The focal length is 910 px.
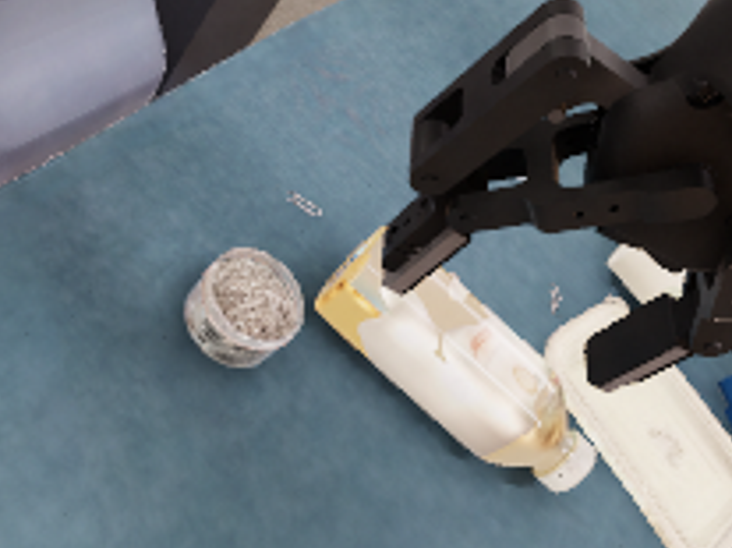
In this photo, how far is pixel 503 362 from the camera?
536 mm

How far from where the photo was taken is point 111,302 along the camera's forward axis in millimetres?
479

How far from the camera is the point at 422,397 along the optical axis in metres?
0.547

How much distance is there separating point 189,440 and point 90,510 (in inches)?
2.63

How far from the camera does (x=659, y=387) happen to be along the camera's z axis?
0.709 meters

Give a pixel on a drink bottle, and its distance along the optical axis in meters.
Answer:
(496, 426), 0.535 meters

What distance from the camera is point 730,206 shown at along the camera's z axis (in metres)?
0.260

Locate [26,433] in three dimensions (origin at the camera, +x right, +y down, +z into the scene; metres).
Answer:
(-0.162, 0.076, 0.416)

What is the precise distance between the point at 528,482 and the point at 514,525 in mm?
34

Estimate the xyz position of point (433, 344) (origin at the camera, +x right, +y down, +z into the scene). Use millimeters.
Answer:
(35, 40, 523)

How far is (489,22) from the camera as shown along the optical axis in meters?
0.854

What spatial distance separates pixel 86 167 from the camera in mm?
515

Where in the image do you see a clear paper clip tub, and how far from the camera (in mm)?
(213,334), 482 mm

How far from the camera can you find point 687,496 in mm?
660
